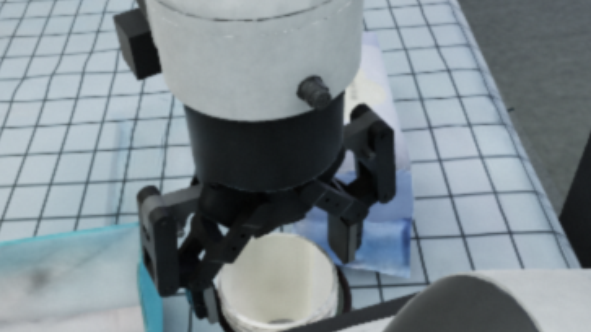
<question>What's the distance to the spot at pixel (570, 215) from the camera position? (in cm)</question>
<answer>83.3 cm</answer>
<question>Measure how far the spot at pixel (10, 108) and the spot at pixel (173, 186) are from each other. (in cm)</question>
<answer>24.4 cm</answer>
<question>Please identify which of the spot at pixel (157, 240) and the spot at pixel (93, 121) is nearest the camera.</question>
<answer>The spot at pixel (157, 240)</answer>
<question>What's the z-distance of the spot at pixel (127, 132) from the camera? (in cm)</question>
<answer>69.1 cm</answer>
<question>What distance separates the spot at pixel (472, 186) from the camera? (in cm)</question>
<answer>61.8 cm</answer>
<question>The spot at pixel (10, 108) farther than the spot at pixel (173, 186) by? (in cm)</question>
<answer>9.9 cm</answer>
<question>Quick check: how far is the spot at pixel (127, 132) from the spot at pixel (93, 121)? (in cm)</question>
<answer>4.9 cm</answer>
